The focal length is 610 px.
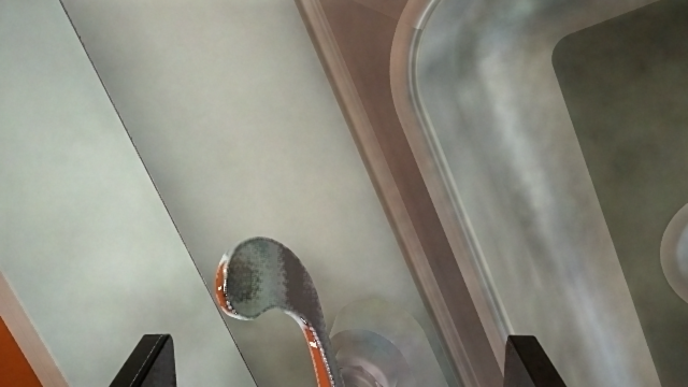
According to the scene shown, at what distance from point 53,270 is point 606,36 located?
0.307 meters

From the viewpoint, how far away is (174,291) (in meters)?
0.333

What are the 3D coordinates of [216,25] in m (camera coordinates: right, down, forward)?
(-0.061, -0.081, 0.291)

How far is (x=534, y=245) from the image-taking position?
1.199ft

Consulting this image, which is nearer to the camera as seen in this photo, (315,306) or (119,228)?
(315,306)

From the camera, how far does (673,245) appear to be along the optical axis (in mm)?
364

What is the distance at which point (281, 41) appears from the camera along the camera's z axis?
0.925ft

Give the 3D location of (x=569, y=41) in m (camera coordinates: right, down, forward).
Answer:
(0.127, -0.086, 0.341)

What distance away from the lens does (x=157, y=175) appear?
33.8cm

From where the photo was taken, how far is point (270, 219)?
0.322 meters

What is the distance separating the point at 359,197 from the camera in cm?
29.7

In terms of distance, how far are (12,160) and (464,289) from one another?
0.708ft

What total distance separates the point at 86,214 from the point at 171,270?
0.059 metres

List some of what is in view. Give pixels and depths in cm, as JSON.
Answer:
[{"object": "faucet handle", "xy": [253, 284], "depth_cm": 21.7}]

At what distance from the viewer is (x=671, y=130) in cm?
34.0

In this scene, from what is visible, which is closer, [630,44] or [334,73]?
[334,73]

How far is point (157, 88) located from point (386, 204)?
0.135 m

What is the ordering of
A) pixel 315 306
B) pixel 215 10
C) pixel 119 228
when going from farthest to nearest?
pixel 119 228 > pixel 215 10 > pixel 315 306
